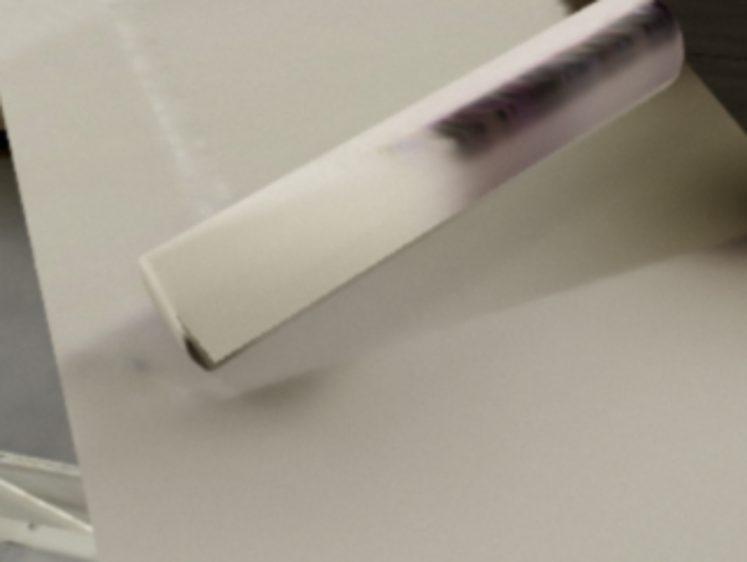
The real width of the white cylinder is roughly 5 cm.
